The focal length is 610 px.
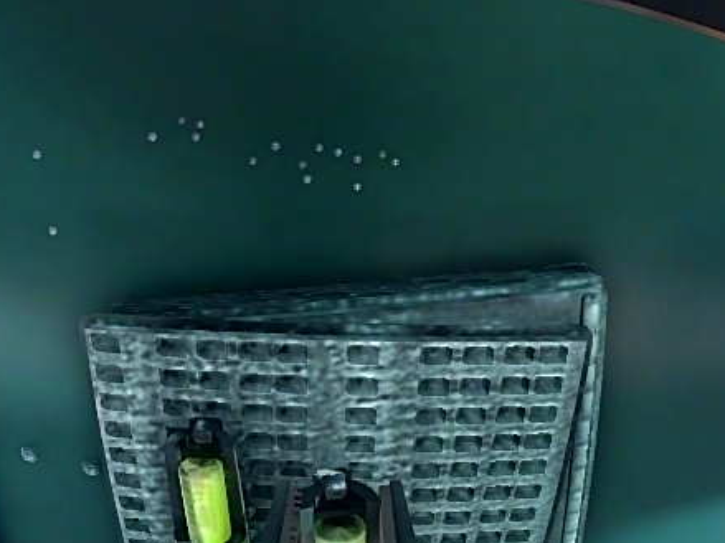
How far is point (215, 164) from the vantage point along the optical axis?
0.195 m

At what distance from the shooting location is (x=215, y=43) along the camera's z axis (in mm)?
183

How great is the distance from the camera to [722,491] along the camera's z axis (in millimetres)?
246

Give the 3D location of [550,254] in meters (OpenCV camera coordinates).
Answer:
(0.066, -0.005, 0.207)

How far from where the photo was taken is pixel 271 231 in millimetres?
203

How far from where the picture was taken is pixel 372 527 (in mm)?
167

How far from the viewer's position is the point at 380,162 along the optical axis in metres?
0.196

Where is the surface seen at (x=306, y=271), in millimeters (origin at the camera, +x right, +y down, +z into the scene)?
(-19, 0, 207)

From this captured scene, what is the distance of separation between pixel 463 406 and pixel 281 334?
0.064 metres

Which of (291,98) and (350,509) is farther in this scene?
(291,98)

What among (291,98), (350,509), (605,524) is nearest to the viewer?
(350,509)

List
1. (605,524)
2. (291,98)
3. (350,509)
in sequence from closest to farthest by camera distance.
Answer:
1. (350,509)
2. (291,98)
3. (605,524)

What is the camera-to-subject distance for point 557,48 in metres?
0.185

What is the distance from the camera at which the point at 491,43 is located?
18.4 centimetres

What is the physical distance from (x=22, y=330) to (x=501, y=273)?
18.1 cm

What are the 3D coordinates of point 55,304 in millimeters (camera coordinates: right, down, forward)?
(-114, 13, 210)

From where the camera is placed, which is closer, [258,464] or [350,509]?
[350,509]

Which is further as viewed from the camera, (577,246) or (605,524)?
(605,524)

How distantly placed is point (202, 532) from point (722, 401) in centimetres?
21.3

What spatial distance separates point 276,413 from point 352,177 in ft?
0.266

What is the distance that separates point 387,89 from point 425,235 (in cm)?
5.0

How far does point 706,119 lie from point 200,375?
196 millimetres

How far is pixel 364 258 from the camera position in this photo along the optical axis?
0.676 ft
